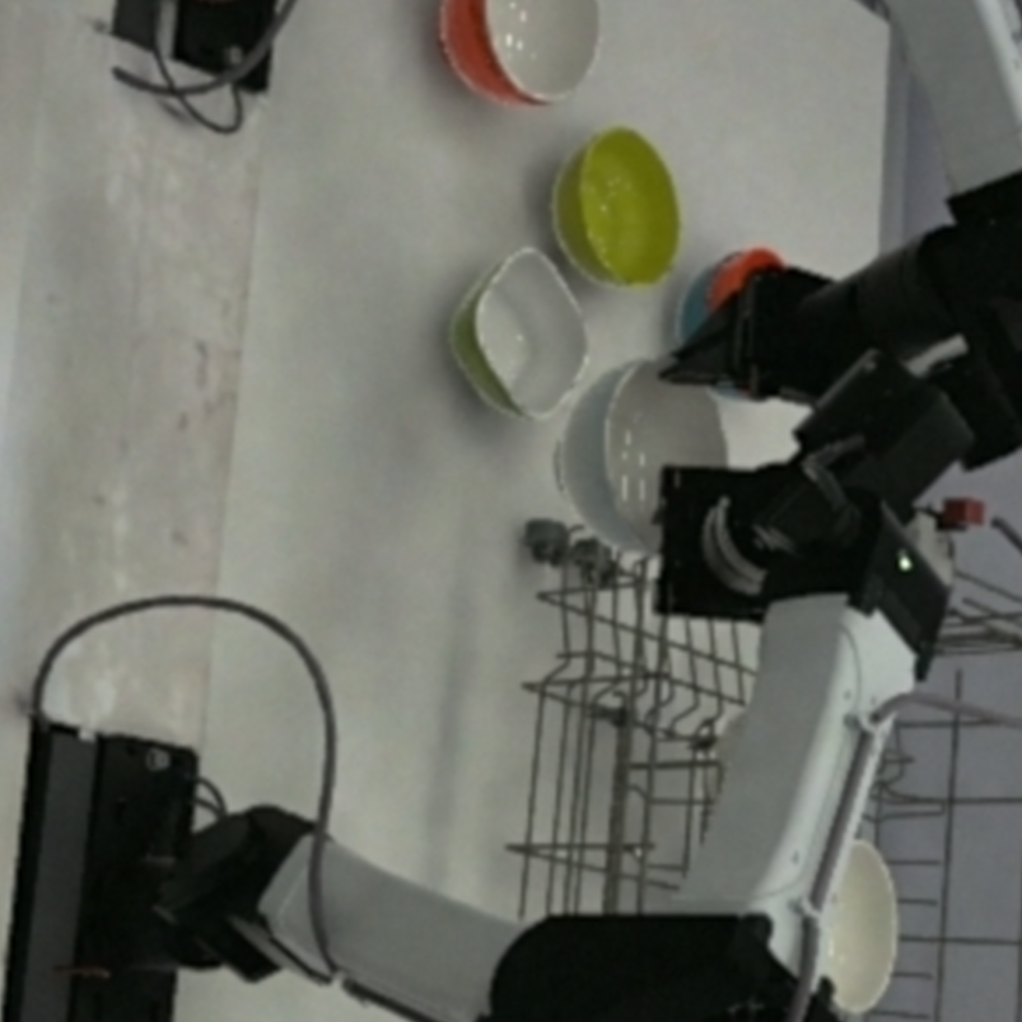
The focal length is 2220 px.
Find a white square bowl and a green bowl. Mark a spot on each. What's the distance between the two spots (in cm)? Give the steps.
White square bowl: at (533, 348), depth ≈ 154.0 cm
Green bowl: at (624, 176), depth ≈ 160.7 cm
Gap across the image ≈ 15.2 cm
Depth gap = 160.7 - 154.0 = 6.7 cm
Straight-line distance = √(gap across the image² + depth gap²) = √(15.2² + 6.7²) = 16.6 cm
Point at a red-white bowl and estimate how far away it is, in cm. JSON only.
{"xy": [533, 1], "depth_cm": 151.8}
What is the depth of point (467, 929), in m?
1.041
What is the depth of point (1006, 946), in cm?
173.8
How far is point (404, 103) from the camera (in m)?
1.481
